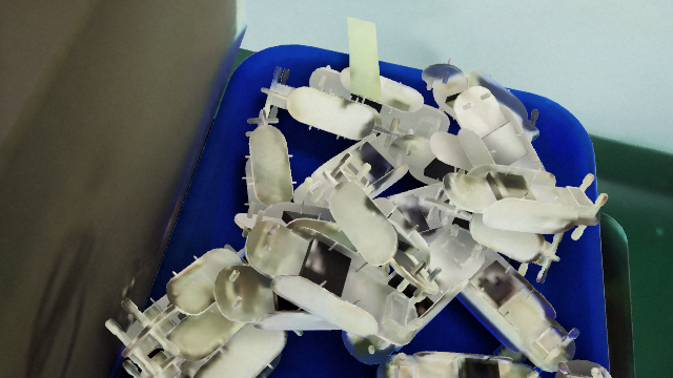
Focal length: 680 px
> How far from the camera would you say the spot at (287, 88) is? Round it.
approximately 41 centimeters
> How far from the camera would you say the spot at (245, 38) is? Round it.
approximately 142 centimeters
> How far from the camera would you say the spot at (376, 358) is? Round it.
approximately 35 centimeters
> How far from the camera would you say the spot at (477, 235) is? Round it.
approximately 36 centimeters
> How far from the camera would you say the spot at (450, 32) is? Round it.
approximately 153 centimeters
